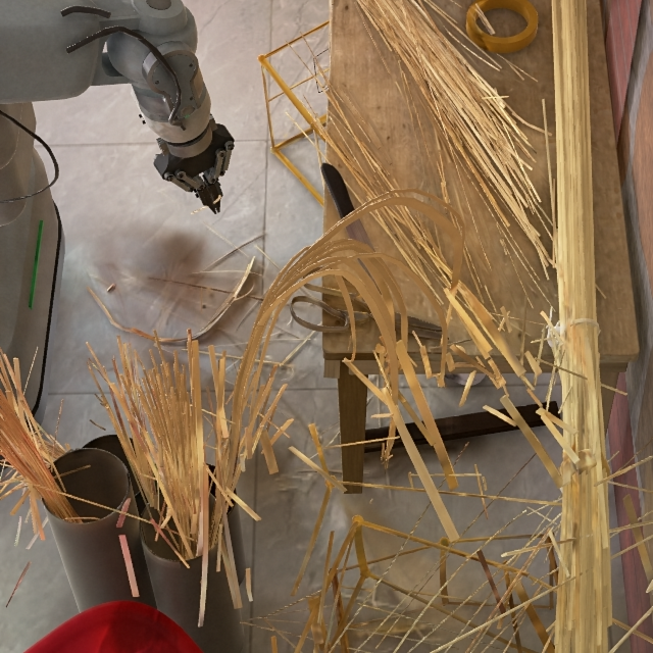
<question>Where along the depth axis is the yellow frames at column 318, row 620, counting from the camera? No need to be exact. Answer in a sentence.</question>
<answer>I'd say 206 cm.</answer>
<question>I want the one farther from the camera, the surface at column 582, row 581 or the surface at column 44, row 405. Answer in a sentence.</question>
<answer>My answer is the surface at column 44, row 405.</answer>
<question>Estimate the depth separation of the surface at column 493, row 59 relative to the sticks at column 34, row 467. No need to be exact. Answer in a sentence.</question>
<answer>The surface at column 493, row 59 sits 45 cm further back.</answer>
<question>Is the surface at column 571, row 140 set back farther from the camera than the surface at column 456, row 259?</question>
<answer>Yes.</answer>
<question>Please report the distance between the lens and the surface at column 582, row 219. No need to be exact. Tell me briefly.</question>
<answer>230 cm, roughly.</answer>
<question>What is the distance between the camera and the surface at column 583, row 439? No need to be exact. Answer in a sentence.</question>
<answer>The camera is 211 cm from the surface at column 583, row 439.</answer>
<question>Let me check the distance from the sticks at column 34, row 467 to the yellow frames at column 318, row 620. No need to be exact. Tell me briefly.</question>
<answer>roughly 38 cm</answer>
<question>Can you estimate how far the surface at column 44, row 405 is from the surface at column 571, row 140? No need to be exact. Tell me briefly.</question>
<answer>Roughly 88 cm.</answer>
